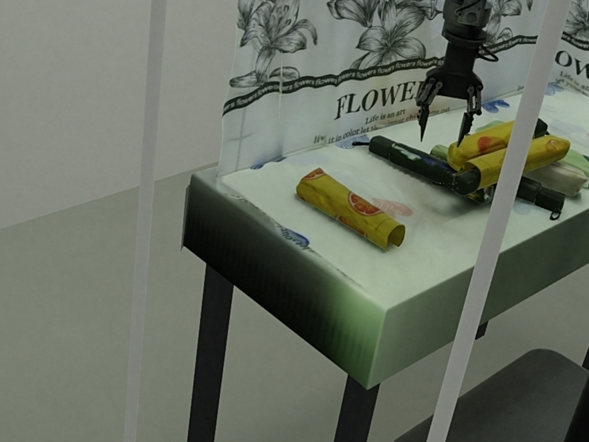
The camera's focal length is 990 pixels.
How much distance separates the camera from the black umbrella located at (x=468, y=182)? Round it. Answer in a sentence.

The black umbrella located at (x=468, y=182) appears at a camera distance of 1.7m.

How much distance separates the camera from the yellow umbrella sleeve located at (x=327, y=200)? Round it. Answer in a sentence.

The yellow umbrella sleeve located at (x=327, y=200) appears at a camera distance of 1.6m.

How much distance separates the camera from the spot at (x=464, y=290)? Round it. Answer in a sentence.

The spot at (x=464, y=290) appears at a camera distance of 1.6m.

